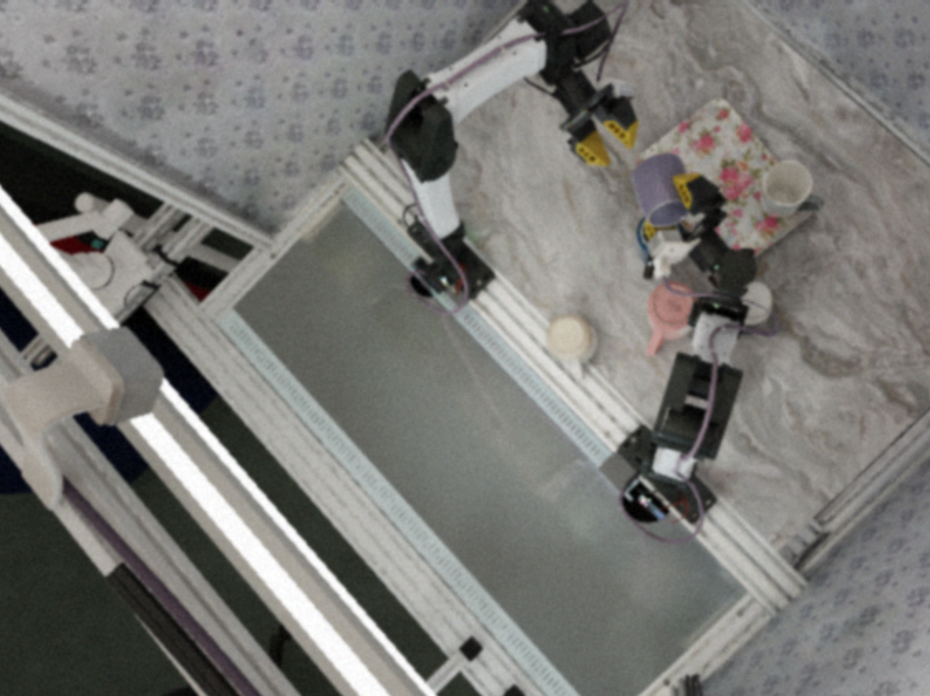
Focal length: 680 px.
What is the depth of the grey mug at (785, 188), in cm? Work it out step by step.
Real span ≈ 9.3 cm
Opposite edges: (760, 192), (812, 184)
Apparent span = √((812 − 760)² + (192 − 184)²) = 53 px
Distance = focal length × real span ÷ apparent span = 680 × 9.3 ÷ 53 = 119.3 cm
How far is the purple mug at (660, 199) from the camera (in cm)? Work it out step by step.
Real span ≈ 11.3 cm
Opposite edges: (657, 154), (662, 226)
Apparent span = √((662 − 657)² + (226 − 154)²) = 72 px
Distance = focal length × real span ÷ apparent span = 680 × 11.3 ÷ 72 = 106.7 cm
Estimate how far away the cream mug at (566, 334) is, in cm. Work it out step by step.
Real span ≈ 10.2 cm
Opposite edges: (553, 319), (588, 359)
Apparent span = √((588 − 553)² + (359 − 319)²) = 53 px
Distance = focal length × real span ÷ apparent span = 680 × 10.2 ÷ 53 = 130.9 cm
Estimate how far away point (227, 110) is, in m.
1.115
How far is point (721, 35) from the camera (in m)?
1.332
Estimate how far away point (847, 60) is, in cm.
127.9
